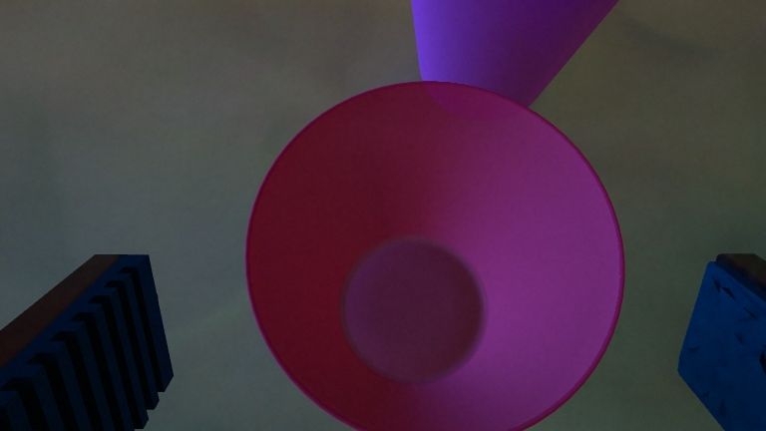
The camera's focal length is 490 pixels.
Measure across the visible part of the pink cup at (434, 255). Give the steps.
Real span ≈ 8.0 cm
Edge pixels: (244, 255), (624, 255)
Apparent span = 624 − 244 = 380 px
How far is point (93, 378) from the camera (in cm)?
6.3
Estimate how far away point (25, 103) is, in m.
0.207
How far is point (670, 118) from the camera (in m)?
0.202
